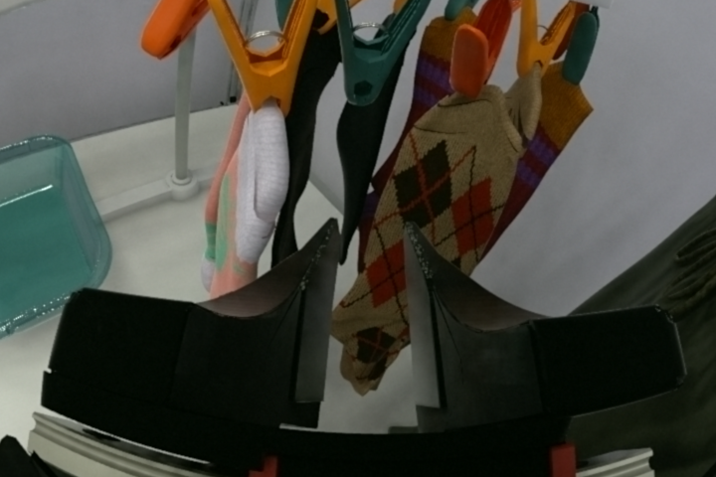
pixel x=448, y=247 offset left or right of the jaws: Right: 2.0 inches.
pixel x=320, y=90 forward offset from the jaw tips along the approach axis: 5.1 inches.
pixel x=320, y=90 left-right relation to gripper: Left.
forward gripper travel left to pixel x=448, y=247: 1.2 inches.
